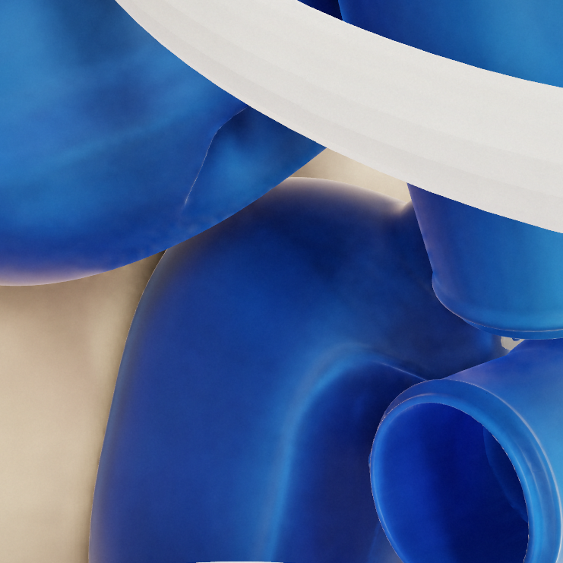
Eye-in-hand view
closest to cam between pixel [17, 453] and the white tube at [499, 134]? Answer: white tube at [499, 134]
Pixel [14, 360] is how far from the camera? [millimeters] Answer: 320
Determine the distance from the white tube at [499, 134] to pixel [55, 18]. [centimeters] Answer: 12.3
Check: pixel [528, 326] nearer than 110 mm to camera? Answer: no
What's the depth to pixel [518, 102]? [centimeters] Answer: 10.4
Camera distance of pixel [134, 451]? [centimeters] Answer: 32.4
